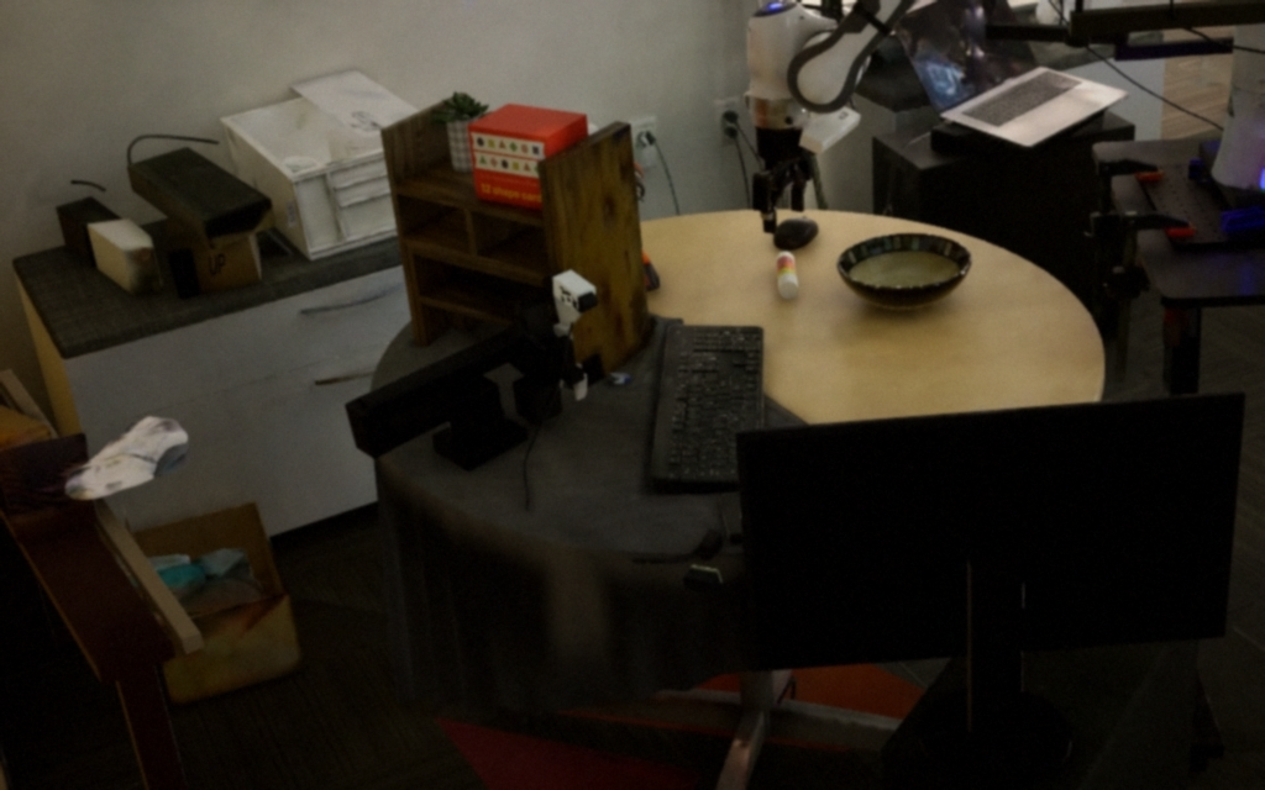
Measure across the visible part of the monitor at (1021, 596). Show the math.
True size ~ 57.0 cm
Edges: (747, 618), (1229, 580)
Size in the image = sqrt((1229 - 747)**2 + (618 - 580)**2) = 483 px
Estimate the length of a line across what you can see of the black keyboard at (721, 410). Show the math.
True size ~ 14.2 cm
Edges: (659, 403), (763, 415)
Size in the image = sqrt((763 - 659)**2 + (415 - 403)**2) = 105 px
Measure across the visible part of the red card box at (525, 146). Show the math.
True size ~ 14.2 cm
Edges: (517, 204), (531, 106)
Size in the image = sqrt((531 - 517)**2 + (204 - 106)**2) = 99 px
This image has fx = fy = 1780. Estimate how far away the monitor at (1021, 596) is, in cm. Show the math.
Depth = focal length * true size / size in the image = 1780 * 57.0 / 483 = 210.1 cm
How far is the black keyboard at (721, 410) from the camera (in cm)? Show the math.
Depth = focal length * true size / size in the image = 1780 * 14.2 / 105 = 240.7 cm
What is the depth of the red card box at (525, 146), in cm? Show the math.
Depth = focal length * true size / size in the image = 1780 * 14.2 / 99 = 255.3 cm
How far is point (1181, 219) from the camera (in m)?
2.541
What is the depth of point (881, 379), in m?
2.470
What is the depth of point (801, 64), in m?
2.536
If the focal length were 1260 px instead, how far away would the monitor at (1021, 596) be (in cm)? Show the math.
Depth = focal length * true size / size in the image = 1260 * 57.0 / 483 = 148.7 cm
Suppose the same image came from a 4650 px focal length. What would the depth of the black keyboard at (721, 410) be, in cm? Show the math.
Depth = focal length * true size / size in the image = 4650 * 14.2 / 105 = 628.9 cm
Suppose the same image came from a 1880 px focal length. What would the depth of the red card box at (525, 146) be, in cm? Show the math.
Depth = focal length * true size / size in the image = 1880 * 14.2 / 99 = 269.7 cm
